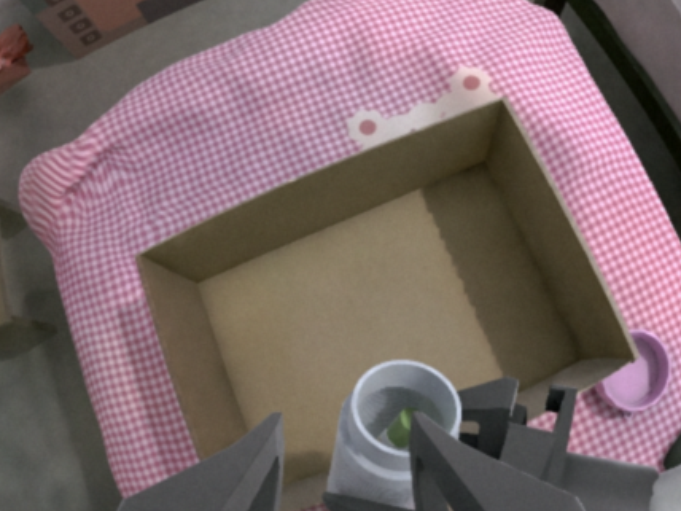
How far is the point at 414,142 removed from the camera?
0.37 metres

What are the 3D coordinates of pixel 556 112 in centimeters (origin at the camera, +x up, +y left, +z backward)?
(13.4, -20.1, -44.2)

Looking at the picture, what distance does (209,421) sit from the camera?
1.142 ft

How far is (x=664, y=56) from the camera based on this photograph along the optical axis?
1.961ft

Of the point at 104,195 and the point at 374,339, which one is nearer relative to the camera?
the point at 374,339

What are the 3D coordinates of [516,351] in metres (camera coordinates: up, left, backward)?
(-0.079, -0.146, -0.407)

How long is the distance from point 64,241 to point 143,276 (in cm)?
18.5

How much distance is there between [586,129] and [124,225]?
0.46m

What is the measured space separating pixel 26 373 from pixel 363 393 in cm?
98.0

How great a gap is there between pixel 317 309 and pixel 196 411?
0.467ft

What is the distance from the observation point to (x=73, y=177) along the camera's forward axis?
0.47 metres

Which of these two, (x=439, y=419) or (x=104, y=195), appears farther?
(x=104, y=195)

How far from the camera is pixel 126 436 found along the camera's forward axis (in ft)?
1.39

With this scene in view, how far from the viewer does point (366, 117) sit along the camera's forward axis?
475mm

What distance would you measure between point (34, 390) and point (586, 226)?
1014 mm

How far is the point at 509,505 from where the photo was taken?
8.1 cm

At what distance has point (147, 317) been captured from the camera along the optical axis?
455mm

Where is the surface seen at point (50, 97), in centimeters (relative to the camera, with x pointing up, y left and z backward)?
(37.9, 70.1, -107.4)

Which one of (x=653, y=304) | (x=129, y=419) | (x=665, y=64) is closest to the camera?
(x=653, y=304)

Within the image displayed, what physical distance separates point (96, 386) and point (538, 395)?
385 mm

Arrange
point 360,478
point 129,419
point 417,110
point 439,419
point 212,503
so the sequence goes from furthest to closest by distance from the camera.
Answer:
point 417,110 → point 129,419 → point 439,419 → point 360,478 → point 212,503

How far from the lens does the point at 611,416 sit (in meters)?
0.39
